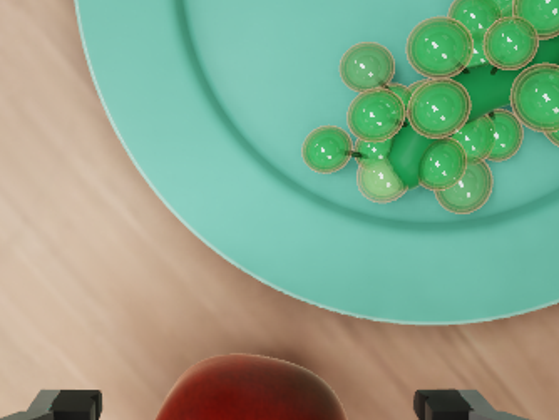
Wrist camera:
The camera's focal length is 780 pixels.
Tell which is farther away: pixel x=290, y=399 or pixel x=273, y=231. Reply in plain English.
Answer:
Pixel x=273, y=231, by depth.
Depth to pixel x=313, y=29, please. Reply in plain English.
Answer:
I'd say 268 mm.
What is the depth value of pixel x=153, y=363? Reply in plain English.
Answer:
About 285 mm.
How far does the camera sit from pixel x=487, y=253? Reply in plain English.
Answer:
It's roughly 275 mm from the lens.
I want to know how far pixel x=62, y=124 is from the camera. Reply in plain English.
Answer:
It's 272 mm away.
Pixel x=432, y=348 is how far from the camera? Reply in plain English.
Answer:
It's 291 mm away.
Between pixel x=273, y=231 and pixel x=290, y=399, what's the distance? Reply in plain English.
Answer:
Around 62 mm, point to point.
